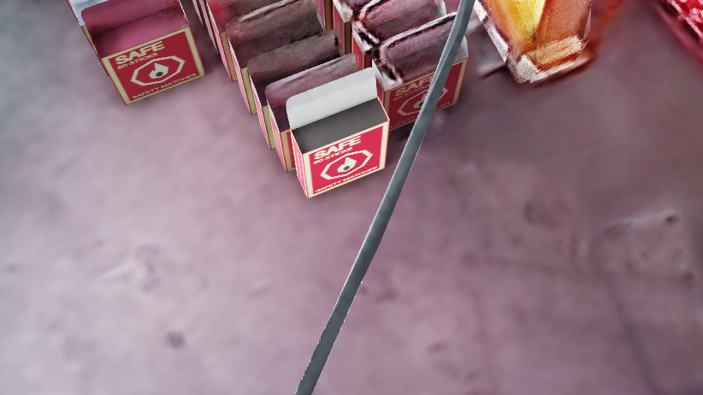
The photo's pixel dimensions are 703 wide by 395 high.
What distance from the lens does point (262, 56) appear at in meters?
0.52

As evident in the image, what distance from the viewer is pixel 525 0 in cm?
55.8

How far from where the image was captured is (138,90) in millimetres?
593

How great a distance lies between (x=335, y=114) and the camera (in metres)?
0.52

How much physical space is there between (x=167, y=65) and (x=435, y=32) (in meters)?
0.18

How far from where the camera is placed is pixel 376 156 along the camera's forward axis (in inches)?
22.12

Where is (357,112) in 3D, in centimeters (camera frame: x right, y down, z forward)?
(0.3, -5.2, 52.1)

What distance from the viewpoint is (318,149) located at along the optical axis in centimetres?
51.1

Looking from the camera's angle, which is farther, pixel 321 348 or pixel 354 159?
pixel 354 159

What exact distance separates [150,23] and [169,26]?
1.3 centimetres

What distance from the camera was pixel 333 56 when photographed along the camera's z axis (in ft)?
1.79

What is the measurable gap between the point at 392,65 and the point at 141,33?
0.16 metres

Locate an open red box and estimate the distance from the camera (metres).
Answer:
(138, 27), 0.553 metres

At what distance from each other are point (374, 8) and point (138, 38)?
15.3 centimetres

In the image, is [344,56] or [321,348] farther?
[344,56]

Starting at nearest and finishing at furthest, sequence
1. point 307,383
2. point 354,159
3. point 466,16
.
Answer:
point 307,383
point 466,16
point 354,159

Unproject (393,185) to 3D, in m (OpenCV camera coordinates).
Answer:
(0.014, -0.004, 0.288)

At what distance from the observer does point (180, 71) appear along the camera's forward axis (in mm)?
593
